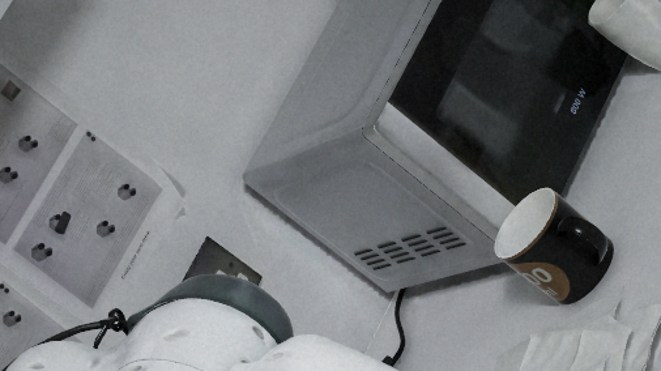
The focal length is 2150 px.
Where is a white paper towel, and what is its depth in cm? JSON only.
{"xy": [632, 357], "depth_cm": 207.9}
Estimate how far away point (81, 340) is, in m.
2.372
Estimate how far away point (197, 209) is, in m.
2.483
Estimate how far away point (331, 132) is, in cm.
234.6
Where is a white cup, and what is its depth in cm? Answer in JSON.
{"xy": [643, 28], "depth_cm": 236.3}
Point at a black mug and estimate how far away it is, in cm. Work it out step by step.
Pixel: (529, 248)
Opposite edges: (511, 211), (597, 284)
Size in pixels = sqrt((597 - 511)^2 + (284 - 211)^2) = 113 px
Actual size ≈ 12.5 cm
Distance = focal length * actual size / size in pixels = 2150 * 12.5 / 113 = 237.8 cm
